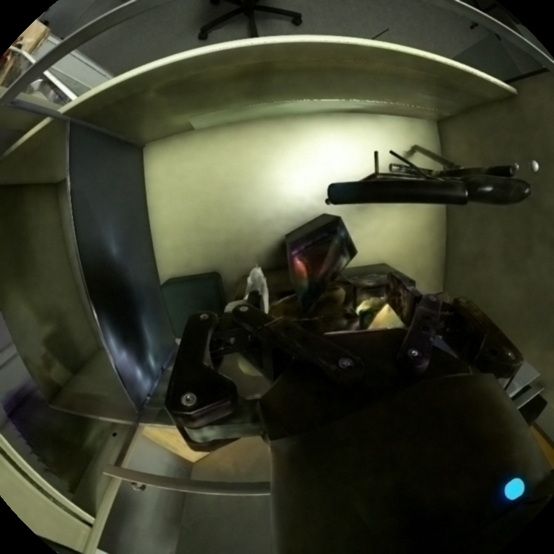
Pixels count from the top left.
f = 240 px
am i right that the spot at 371,118 is further from camera than the spot at 357,506
True or false? -> true
What depth does the camera see the small black tripod at 473,182 at (millimetres)? -> The small black tripod at 473,182 sits 99 millimeters from the camera.
Check: the chair at 247,10 nearer than 300 millimeters to camera? True or false? -> false
Camera-wise, the dark angular container at 317,263 or the spot at 358,367, which is closer? -> Of the dark angular container at 317,263 and the spot at 358,367, the shallower in depth is the spot at 358,367.
Quick one: the spot at 338,269 or the spot at 228,442, which is farther out from the camera? -> In this photo, of the spot at 228,442 and the spot at 338,269, the more distant one is the spot at 338,269.
How much distance separates the camera from the spot at 465,112 (millimetres)? -> The spot at 465,112 appears at a camera distance of 206 millimeters.
how far away is the spot at 157,291 from the camera in this shot
In millimetres, please. -> From the viewpoint of this photo, the spot at 157,291 is 326 millimeters away.
